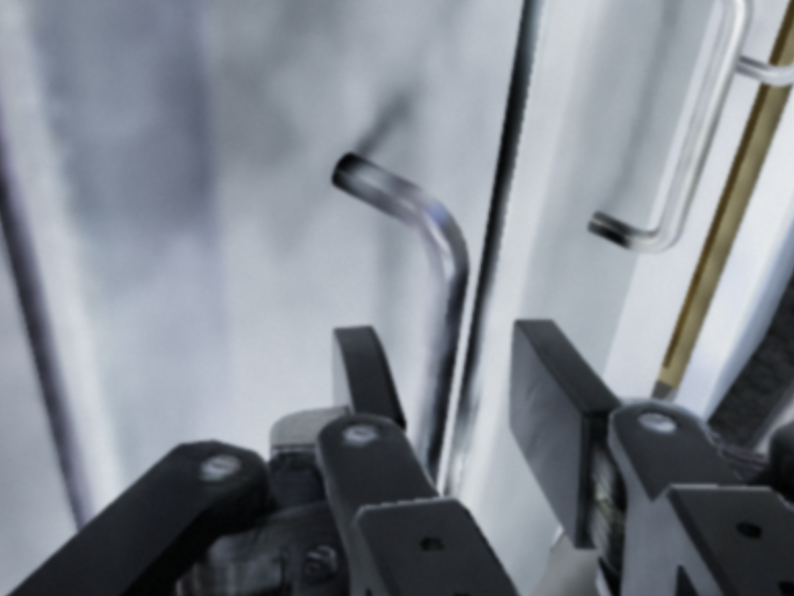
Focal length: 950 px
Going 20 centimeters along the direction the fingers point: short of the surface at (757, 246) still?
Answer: Yes
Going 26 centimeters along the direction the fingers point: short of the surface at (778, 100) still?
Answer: Yes
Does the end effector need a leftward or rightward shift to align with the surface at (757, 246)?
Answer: Right!
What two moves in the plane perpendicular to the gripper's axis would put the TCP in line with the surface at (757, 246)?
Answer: Right: 25.9 centimeters; down: 9.3 centimeters
